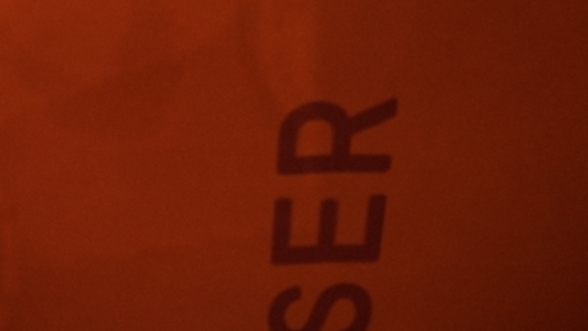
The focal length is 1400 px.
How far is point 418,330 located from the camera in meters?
0.11

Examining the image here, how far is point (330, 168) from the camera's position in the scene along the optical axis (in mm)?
101

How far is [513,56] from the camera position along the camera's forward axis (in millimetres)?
98

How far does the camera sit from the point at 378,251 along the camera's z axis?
106mm

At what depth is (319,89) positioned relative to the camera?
0.319ft

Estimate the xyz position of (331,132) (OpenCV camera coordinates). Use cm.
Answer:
(0.3, -0.2, 9.9)

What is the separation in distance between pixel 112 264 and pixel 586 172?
0.04 meters

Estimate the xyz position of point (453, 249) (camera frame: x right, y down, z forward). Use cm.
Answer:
(1.2, 0.6, 10.6)

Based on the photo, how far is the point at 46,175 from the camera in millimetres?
97

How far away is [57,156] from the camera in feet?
0.32

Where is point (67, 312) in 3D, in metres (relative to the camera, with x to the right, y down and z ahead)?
(-0.017, 0.011, 0.104)

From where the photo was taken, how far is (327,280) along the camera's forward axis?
0.11 metres

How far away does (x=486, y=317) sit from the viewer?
111mm
